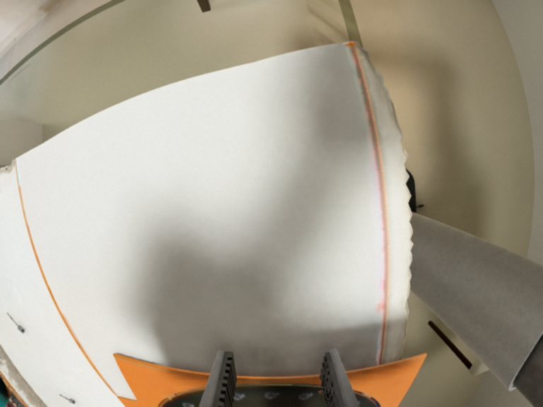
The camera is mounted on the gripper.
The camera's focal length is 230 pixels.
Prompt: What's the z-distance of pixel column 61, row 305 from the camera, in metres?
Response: I'd estimate 0.103 m.

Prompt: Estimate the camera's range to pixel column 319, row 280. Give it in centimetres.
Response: Approximately 9.9 cm.

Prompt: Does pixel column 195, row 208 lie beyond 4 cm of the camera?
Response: yes

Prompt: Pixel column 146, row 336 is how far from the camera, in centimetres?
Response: Depth: 10.5 cm.

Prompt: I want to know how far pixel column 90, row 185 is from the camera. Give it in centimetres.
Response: It's about 9.1 cm away.

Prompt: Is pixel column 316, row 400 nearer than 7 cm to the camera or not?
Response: no

